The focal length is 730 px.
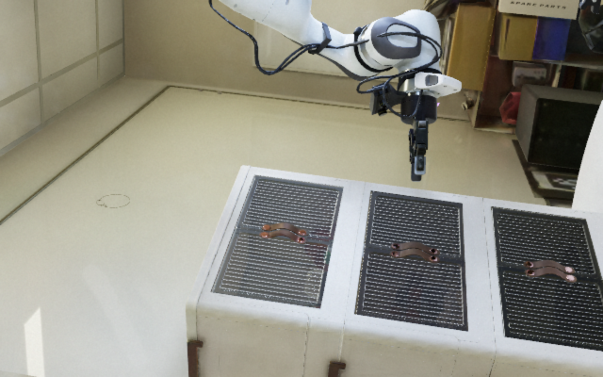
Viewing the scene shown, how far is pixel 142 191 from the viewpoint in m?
2.57

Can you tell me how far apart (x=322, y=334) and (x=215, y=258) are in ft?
0.87

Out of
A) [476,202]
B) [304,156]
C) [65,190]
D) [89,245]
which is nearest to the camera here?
[476,202]

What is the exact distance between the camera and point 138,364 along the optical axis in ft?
5.52

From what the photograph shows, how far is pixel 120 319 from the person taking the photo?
1842mm

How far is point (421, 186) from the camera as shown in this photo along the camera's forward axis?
2.84m

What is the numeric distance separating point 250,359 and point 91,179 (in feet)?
4.86

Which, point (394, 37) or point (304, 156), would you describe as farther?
point (304, 156)

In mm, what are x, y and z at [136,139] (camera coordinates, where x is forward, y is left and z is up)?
(3060, 698, 209)

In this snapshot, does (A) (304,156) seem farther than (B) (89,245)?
Yes

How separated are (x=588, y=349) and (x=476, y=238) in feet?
1.07

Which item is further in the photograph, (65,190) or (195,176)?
(195,176)

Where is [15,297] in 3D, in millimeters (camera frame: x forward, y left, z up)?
(1893, 747, -284)

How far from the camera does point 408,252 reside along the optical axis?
1.44 metres

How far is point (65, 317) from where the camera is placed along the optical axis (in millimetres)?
1830

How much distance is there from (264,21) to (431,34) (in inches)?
14.00

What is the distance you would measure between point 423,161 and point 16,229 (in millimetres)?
1389

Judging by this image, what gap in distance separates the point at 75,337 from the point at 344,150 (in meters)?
1.66

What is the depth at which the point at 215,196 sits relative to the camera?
8.483 ft

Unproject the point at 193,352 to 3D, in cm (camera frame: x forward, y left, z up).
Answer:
(136.0, 20.2, -30.7)

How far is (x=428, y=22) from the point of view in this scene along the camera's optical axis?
1.49 m

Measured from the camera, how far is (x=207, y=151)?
2997 mm

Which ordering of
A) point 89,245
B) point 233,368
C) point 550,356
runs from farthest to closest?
point 89,245, point 233,368, point 550,356
